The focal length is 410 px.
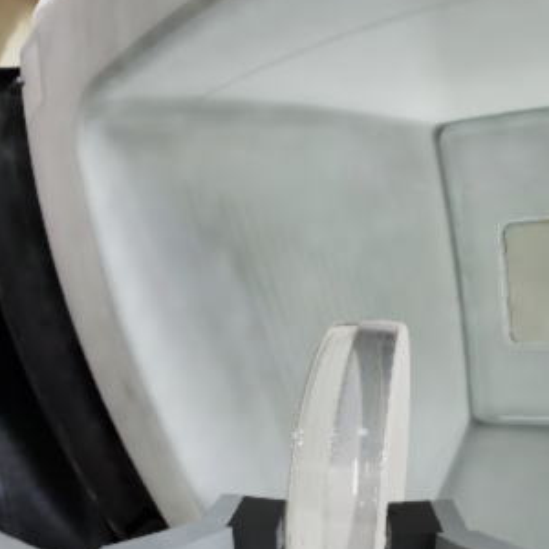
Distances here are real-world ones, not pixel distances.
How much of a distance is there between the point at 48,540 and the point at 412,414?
197 mm

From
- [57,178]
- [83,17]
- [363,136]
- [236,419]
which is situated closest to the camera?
[83,17]

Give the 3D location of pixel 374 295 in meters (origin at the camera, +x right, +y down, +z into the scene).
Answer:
(0.045, 0.010, 0.181)

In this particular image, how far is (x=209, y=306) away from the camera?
0.106m

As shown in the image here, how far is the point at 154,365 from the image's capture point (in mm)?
92

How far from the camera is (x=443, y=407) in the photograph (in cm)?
26.1

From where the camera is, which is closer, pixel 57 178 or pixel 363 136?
pixel 57 178

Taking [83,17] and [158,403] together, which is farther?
[158,403]

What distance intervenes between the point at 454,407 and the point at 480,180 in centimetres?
17.6

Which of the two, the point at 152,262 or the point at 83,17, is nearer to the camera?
the point at 83,17

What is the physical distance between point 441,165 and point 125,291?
264 mm

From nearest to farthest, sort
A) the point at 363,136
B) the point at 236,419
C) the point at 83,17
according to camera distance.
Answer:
the point at 83,17 → the point at 236,419 → the point at 363,136

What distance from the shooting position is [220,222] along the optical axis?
110mm

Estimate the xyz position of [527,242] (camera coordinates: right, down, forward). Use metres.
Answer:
(0.184, -0.025, 0.256)

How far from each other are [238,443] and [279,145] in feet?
0.308

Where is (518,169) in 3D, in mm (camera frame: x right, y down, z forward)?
(172, -77, 247)

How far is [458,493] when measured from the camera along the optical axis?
0.252m

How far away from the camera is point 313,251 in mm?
144

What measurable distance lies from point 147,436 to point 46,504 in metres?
0.082

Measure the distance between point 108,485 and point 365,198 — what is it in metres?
0.159

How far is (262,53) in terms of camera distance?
7.3 cm

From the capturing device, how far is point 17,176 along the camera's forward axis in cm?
11.0

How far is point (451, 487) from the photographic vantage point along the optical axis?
0.850 feet
